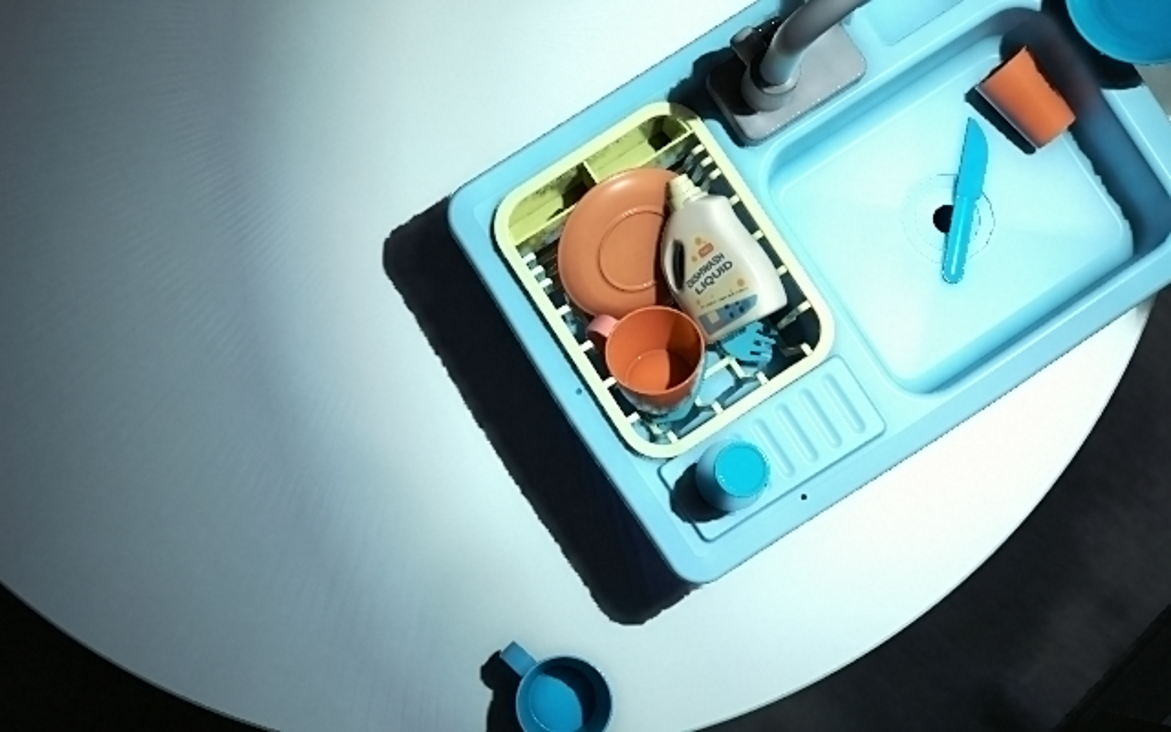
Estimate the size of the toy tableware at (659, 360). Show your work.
Actual size ≈ 6.2 cm
Edge pixels: (630, 313), (686, 402)
Apparent size = √((686 - 630)² + (402 - 313)²) = 105 px
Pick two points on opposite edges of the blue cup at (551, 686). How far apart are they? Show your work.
Actual size ≈ 5.5 cm
Edge pixels: (519, 686), (609, 686)
Apparent size = 609 - 519 = 90 px
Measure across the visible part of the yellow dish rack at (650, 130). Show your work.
Actual size ≈ 18.0 cm
Edge pixels: (578, 148), (749, 409)
Apparent size = √((749 - 578)² + (409 - 148)²) = 312 px
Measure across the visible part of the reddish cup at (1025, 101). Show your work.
Actual size ≈ 3.5 cm
Edge pixels: (1006, 118), (1051, 80)
Apparent size = √((1051 - 1006)² + (118 - 80)²) = 59 px
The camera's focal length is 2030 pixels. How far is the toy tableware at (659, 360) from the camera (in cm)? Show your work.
Depth = focal length · actual size / apparent size = 2030 · 6.2 / 105 = 119.9 cm
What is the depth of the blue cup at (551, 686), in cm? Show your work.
Depth = focal length · actual size / apparent size = 2030 · 5.5 / 90 = 124.1 cm
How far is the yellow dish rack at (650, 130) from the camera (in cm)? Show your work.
Depth = focal length · actual size / apparent size = 2030 · 18.0 / 312 = 117.1 cm
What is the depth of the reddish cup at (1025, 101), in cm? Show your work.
Depth = focal length · actual size / apparent size = 2030 · 3.5 / 59 = 120.4 cm
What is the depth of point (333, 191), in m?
1.270
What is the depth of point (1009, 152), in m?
1.251
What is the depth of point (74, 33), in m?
1.271
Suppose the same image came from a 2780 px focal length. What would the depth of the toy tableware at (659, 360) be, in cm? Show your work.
Depth = focal length · actual size / apparent size = 2780 · 6.2 / 105 = 164.2 cm
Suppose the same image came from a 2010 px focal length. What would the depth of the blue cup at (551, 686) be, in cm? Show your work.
Depth = focal length · actual size / apparent size = 2010 · 5.5 / 90 = 122.8 cm
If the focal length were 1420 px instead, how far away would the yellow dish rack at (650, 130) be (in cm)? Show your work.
Depth = focal length · actual size / apparent size = 1420 · 18.0 / 312 = 81.9 cm
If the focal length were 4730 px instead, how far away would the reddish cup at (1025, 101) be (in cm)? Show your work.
Depth = focal length · actual size / apparent size = 4730 · 3.5 / 59 = 280.6 cm
